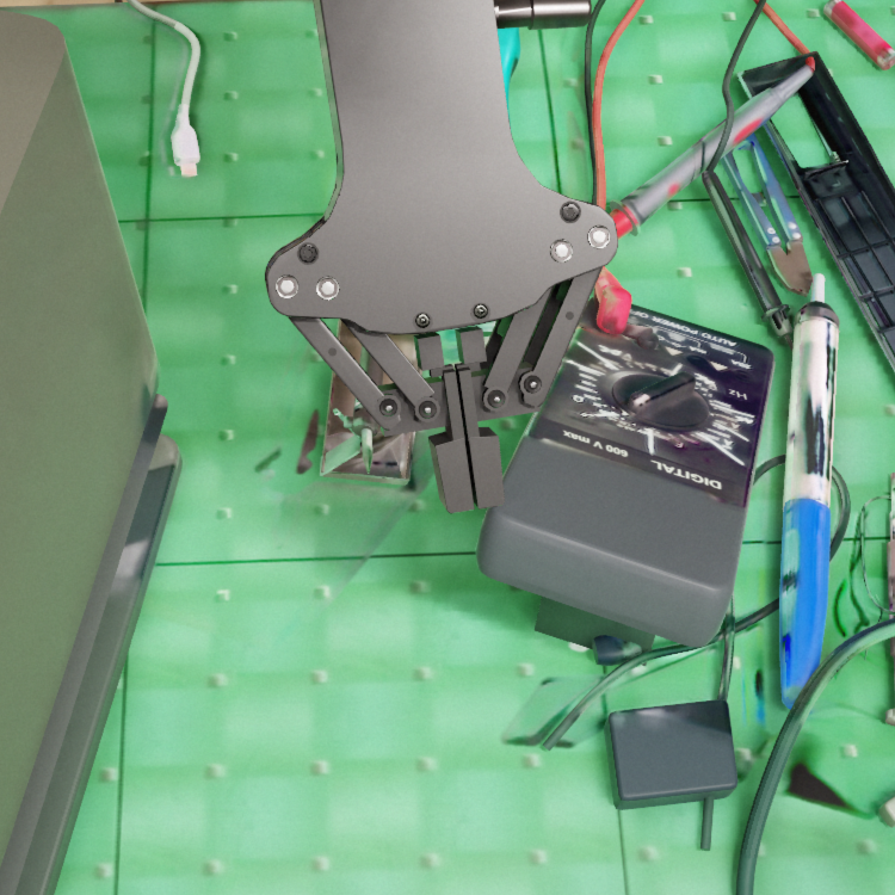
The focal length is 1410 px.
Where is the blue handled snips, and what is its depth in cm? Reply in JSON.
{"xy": [795, 270], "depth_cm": 61.7}
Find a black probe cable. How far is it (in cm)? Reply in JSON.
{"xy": [599, 2], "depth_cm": 67.4}
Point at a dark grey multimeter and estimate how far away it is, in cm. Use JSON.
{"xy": [610, 525], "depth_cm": 45.0}
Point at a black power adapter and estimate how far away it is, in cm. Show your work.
Pixel: (687, 744)
Edges: (607, 761), (733, 747)
Apparent size = sqrt((733 - 607)**2 + (761 - 747)**2) = 127 px
True size ~ 4.7 cm
Distance = focal length * true size / apparent size = 1410 * 4.7 / 127 = 52.2 cm
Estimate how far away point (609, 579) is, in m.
0.44
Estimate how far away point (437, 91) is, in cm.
34.6
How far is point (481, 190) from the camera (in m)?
0.35
